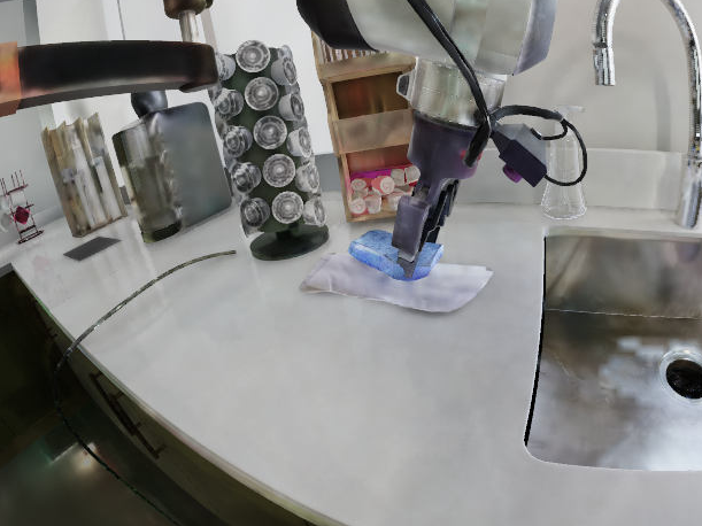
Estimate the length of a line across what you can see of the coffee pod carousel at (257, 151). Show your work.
Real size ≈ 14.7 cm
Endpoints: (224, 160), (311, 139)
Size in the image = sqrt((311 - 224)^2 + (160 - 139)^2) = 89 px
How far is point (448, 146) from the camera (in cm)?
29.7
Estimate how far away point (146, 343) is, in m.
0.406
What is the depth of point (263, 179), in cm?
54.4
